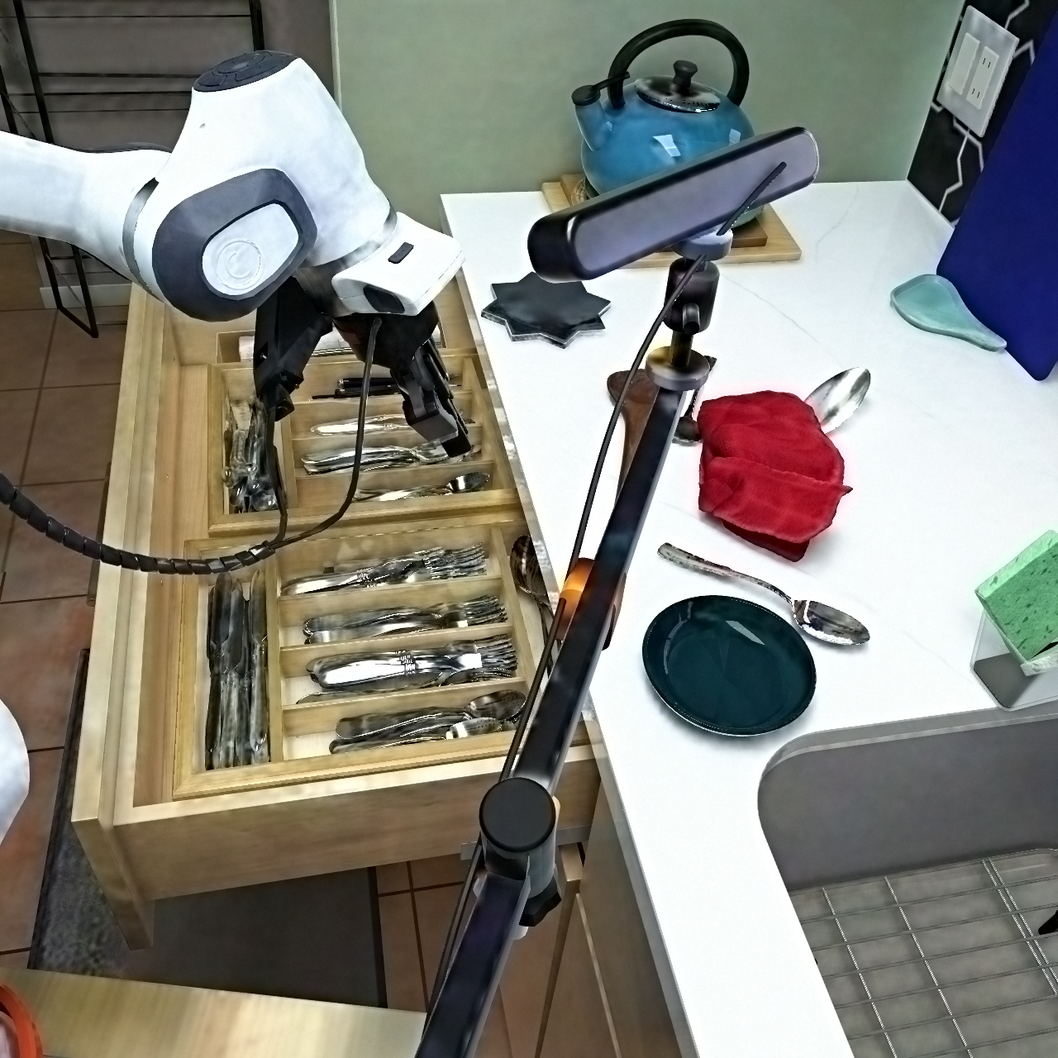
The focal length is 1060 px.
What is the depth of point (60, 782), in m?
1.72
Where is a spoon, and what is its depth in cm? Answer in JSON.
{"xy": [498, 707], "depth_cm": 97.3}
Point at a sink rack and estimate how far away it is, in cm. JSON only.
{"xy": [1051, 926], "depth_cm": 92.5}
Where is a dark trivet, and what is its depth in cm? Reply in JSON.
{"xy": [543, 318], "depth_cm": 112.9}
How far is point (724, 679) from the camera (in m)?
0.79
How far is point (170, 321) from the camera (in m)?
1.33
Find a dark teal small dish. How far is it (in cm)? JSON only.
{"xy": [695, 660], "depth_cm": 80.0}
